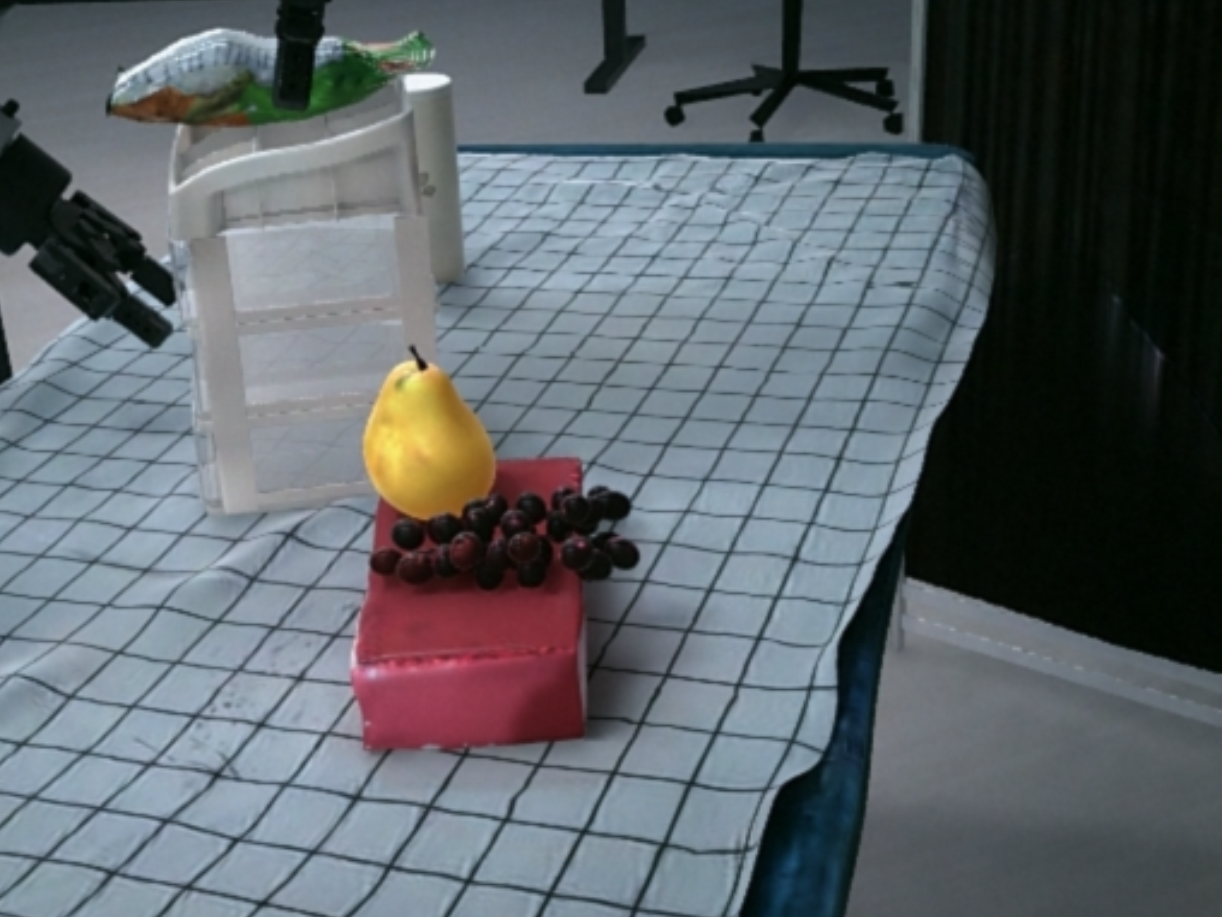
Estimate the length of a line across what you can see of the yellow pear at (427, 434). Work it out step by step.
Physical size ≈ 6.7 cm
Edges: (370, 475), (468, 406)
Size in pixels = √((468 − 370)² + (475 − 406)²) = 120 px
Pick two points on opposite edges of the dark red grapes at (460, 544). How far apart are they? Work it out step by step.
Physical size ≈ 12.5 cm
Edges: (373, 552), (607, 531)
Size in pixels = √((607 − 373)² + (552 − 531)²) = 235 px
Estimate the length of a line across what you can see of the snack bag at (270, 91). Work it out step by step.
Physical size ≈ 5.3 cm
Edges: (270, 38), (270, 122)
Size in pixels = 122 − 38 = 84 px
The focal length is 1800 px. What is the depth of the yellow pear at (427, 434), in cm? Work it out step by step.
Depth = focal length × physical size / size in pixels = 1800 × 6.7 / 120 = 100.5 cm
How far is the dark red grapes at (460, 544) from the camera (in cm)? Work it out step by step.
Depth = focal length × physical size / size in pixels = 1800 × 12.5 / 235 = 95.7 cm
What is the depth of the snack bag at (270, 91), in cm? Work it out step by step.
Depth = focal length × physical size / size in pixels = 1800 × 5.3 / 84 = 113.6 cm
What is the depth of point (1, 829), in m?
0.86
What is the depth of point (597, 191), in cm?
174.2
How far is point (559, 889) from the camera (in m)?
0.79
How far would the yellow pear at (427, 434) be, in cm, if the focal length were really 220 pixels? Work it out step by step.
Depth = focal length × physical size / size in pixels = 220 × 6.7 / 120 = 12.3 cm
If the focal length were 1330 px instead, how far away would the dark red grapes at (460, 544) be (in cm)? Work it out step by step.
Depth = focal length × physical size / size in pixels = 1330 × 12.5 / 235 = 70.7 cm
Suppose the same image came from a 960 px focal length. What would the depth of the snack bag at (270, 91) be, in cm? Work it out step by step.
Depth = focal length × physical size / size in pixels = 960 × 5.3 / 84 = 60.6 cm
